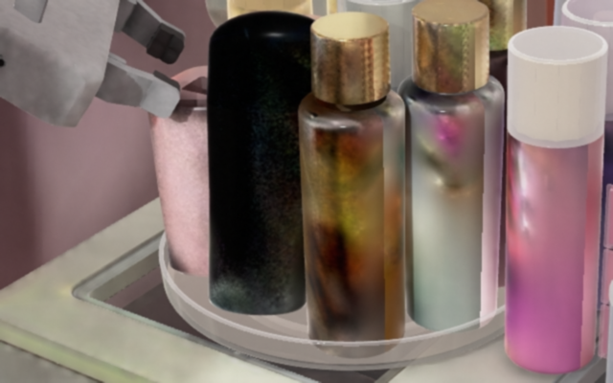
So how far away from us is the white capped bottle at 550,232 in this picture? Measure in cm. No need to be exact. 81 cm.
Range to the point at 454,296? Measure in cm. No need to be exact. 86 cm.
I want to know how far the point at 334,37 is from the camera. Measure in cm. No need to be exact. 78 cm.
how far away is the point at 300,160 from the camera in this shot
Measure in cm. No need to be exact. 82 cm.
